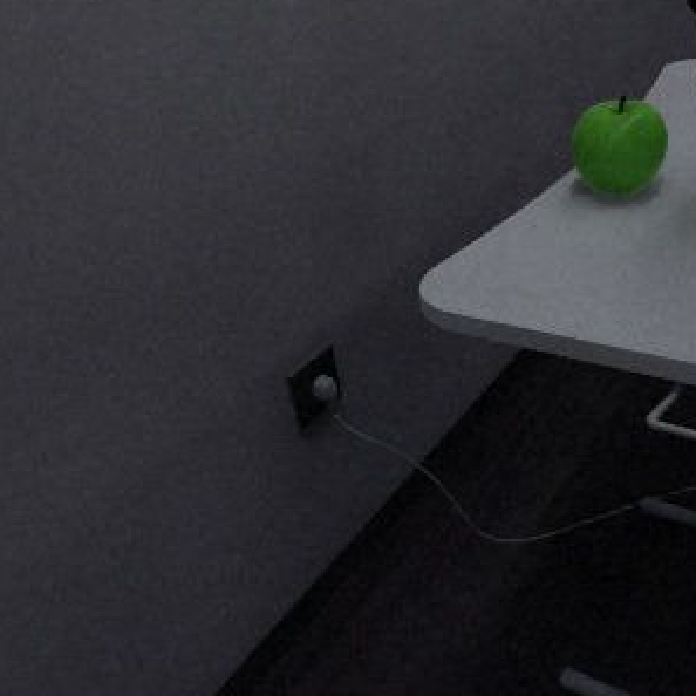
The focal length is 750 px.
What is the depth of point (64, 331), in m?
0.674
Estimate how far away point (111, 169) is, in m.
0.681
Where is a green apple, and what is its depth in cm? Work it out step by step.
Position in the image: (619, 151)
Opposite edges: (572, 145), (667, 145)
Span in pixels = 667 - 572 = 95 px
Real span ≈ 7.6 cm
Depth = focal length * real span / span in pixels = 750 * 7.6 / 95 = 60.0 cm
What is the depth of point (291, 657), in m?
1.049
